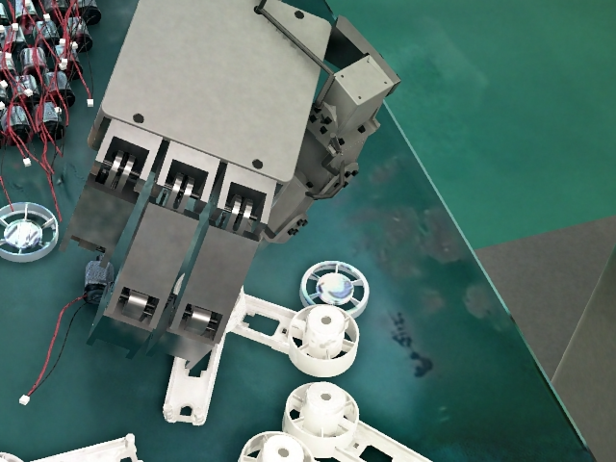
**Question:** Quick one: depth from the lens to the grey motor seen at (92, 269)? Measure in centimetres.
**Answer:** Roughly 72.7 centimeters.

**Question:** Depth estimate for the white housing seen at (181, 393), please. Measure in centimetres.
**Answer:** Roughly 69.2 centimeters.

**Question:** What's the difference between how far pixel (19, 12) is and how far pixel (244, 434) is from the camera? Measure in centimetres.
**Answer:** Roughly 16.7 centimeters.

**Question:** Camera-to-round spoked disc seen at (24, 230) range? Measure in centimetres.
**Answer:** Roughly 75.3 centimeters.

